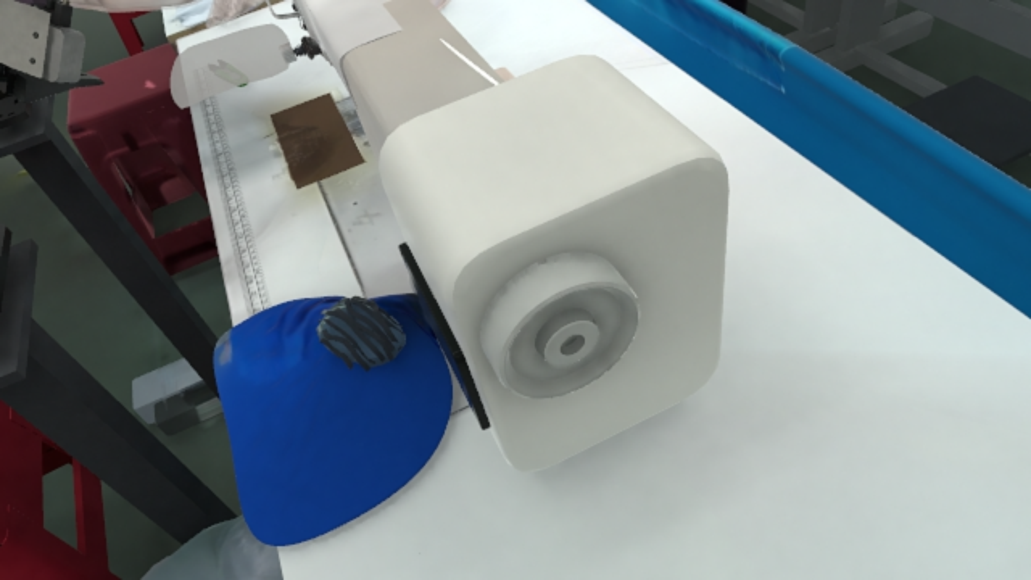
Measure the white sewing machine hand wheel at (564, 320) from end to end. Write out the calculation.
True size: about 7.8 cm
Endpoints: (493, 369), (624, 281)
Size in pixels = sqrt((624 - 493)^2 + (369 - 281)^2) = 158 px
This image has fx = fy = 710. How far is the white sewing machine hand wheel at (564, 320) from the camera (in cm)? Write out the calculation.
Distance = focal length * true size / size in pixels = 710 * 7.8 / 158 = 35.1 cm
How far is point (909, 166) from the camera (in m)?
0.696
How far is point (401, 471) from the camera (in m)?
0.504
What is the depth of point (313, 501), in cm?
49.6
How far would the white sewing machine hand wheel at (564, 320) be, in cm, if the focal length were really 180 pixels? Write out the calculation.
Distance = focal length * true size / size in pixels = 180 * 7.8 / 158 = 8.9 cm
